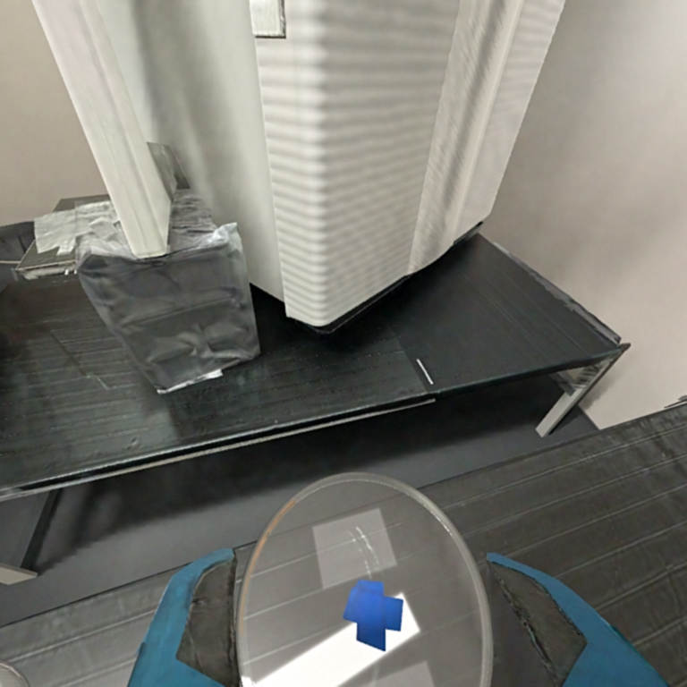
Along the viewing direction, how far away is point x=132, y=256?
Answer:
About 18.6 centimetres
Which one is deeper in the image, point x=316, y=384 or point x=250, y=138?
Answer:
Point x=316, y=384
nearer the camera? point x=258, y=138 or point x=631, y=649
Answer:
Point x=631, y=649
How far does the camera sit from point x=651, y=642?
Answer:
About 14.7 centimetres
